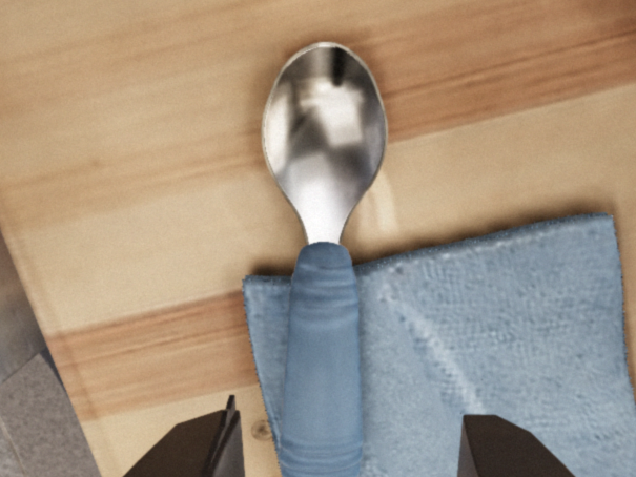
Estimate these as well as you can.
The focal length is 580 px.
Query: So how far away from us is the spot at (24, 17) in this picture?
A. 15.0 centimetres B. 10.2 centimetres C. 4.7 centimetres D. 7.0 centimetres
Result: A.
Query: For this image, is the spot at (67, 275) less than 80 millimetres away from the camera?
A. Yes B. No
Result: B.
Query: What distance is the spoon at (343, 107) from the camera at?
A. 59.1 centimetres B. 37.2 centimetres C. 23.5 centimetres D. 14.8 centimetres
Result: D.
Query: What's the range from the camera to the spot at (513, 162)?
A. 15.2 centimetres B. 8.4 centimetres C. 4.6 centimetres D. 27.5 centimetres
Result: A.
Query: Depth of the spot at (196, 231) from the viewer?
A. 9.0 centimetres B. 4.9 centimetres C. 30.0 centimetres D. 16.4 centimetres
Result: D.
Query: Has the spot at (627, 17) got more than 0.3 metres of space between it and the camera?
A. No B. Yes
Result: A.
